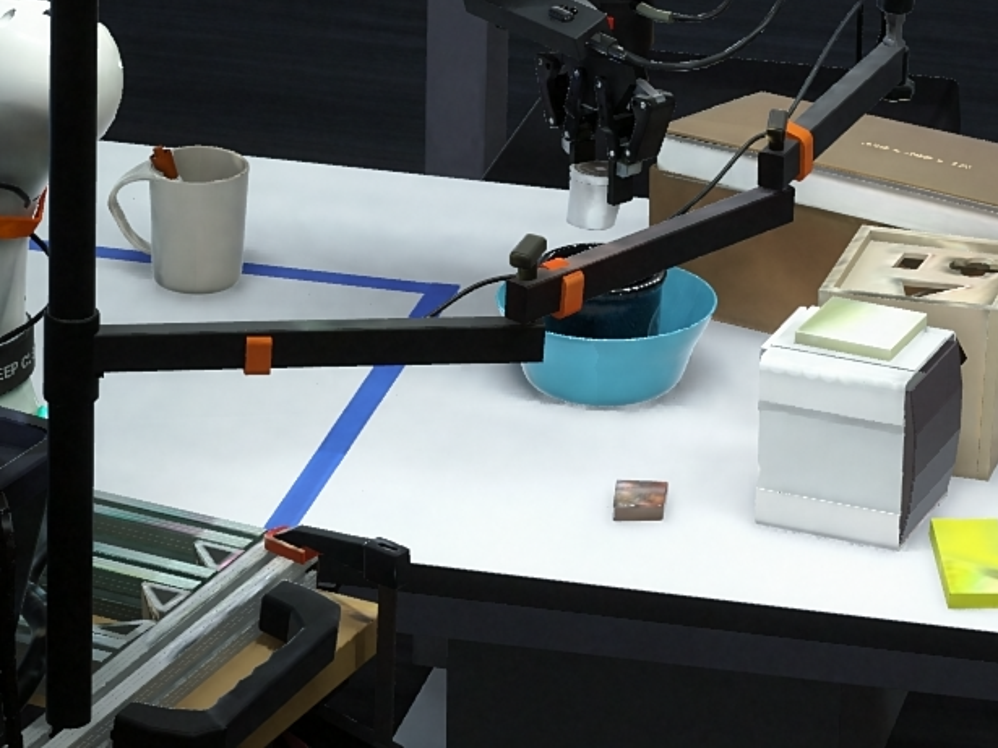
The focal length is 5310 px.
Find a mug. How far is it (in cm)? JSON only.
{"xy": [192, 253], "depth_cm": 433.5}
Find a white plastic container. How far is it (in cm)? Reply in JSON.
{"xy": [826, 414], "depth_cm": 393.6}
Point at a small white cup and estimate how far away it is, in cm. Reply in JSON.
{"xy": [594, 210], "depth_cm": 414.9}
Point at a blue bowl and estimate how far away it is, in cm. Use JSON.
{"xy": [560, 378], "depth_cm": 416.8}
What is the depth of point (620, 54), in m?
3.980
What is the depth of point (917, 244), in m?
4.172
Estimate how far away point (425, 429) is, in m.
4.126
